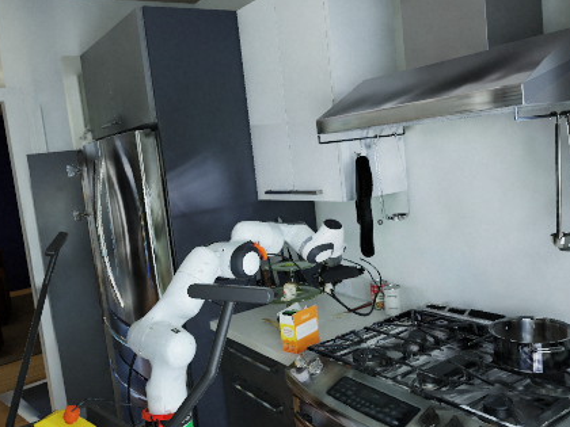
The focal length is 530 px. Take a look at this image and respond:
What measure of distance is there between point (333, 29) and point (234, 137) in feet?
2.315

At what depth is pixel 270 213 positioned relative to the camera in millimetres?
2530

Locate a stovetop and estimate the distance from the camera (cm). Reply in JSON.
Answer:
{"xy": [388, 320], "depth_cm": 203.5}

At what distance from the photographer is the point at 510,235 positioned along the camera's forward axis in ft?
5.976

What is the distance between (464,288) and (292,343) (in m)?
0.676

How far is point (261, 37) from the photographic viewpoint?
2.263 meters

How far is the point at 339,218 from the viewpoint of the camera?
253.6 cm

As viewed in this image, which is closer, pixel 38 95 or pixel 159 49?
pixel 159 49

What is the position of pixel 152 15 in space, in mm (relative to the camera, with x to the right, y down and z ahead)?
(-542, -811, 2168)

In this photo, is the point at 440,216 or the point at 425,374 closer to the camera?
the point at 425,374

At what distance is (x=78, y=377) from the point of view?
2.979m

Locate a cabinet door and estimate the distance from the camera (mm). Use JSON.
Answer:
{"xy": [259, 69], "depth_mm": 2309}

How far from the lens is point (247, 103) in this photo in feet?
7.984

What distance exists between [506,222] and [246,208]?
1.117 m

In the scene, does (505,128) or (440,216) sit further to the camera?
(440,216)

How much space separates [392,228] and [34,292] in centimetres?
199.7

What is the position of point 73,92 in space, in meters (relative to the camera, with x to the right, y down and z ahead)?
(-1.163, -0.665, 2.900)

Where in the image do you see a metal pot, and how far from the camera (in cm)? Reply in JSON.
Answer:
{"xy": [535, 338], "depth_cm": 162.9}

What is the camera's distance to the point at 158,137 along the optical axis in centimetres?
222.9

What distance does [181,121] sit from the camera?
2255mm

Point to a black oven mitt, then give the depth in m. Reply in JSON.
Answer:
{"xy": [364, 201], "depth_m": 1.837}
